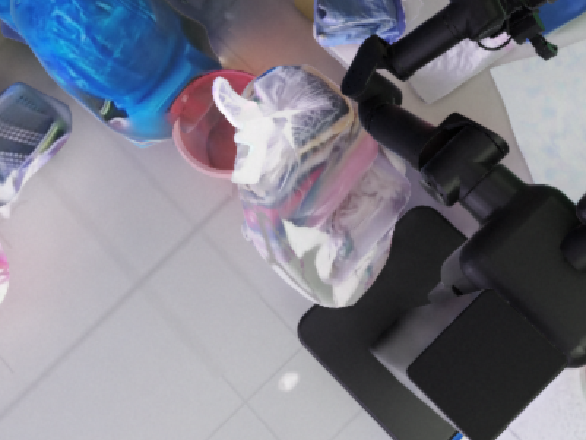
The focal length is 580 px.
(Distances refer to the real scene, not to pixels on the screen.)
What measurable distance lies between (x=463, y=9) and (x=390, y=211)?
0.684 meters

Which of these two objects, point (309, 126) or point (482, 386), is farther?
point (309, 126)

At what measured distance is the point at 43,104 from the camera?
214.6 centimetres

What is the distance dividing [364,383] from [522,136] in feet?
2.836

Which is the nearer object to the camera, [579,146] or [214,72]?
[579,146]

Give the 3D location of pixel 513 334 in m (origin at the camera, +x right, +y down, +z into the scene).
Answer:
(0.313, 0.162, 0.850)

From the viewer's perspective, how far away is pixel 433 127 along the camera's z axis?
1090mm

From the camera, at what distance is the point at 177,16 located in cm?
203.6

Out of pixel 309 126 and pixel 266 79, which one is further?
pixel 266 79

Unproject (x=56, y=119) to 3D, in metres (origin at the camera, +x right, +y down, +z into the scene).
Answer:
(-0.914, -0.390, 2.192)

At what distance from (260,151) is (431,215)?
2.597 ft

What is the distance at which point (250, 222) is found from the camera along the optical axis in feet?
4.738

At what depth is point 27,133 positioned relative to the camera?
7.154 feet

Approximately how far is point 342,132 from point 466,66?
0.392m

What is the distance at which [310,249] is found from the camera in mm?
1594

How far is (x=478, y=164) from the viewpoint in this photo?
1.015 metres

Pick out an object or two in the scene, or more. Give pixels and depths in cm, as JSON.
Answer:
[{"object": "blue sack", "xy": [120, 28], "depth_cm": 178.9}]

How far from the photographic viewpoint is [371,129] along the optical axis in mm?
1201
